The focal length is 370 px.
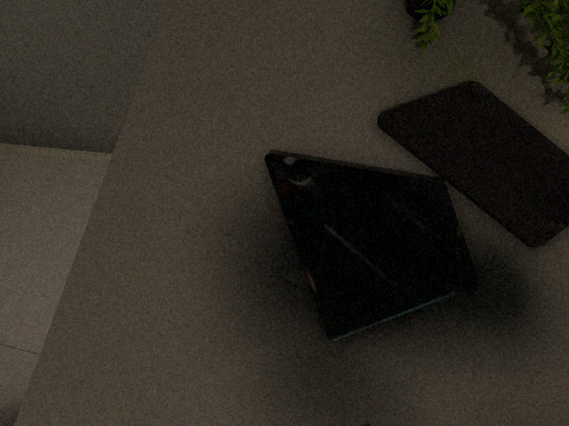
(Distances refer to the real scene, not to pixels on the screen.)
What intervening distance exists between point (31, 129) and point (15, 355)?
0.732 meters

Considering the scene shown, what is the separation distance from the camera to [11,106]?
1.068 meters

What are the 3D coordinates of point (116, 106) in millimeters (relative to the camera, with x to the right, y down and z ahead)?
(-434, -277, 951)

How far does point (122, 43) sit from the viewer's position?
710mm

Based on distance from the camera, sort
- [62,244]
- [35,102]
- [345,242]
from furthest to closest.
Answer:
1. [62,244]
2. [35,102]
3. [345,242]

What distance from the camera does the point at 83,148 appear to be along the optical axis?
1.286 meters

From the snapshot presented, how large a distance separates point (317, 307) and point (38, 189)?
4.765ft

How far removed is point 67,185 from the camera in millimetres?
1357

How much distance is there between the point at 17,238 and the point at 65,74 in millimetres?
766

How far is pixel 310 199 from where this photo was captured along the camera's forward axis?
31.5 cm

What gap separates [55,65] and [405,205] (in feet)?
2.861

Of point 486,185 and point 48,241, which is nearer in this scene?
point 486,185

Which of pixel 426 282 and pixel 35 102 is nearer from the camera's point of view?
pixel 426 282

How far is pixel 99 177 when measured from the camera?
52.87 inches

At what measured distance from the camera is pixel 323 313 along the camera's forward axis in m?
0.282

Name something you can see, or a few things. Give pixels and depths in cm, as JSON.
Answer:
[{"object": "green plant", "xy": [556, 23], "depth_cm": 26.2}, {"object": "dark rectangular slab", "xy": [532, 189], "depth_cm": 28.7}, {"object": "dark phone", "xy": [412, 229], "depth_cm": 29.1}]

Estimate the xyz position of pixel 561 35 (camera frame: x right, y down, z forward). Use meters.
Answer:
(0.196, -0.125, 0.260)

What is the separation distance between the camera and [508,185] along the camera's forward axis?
291 millimetres
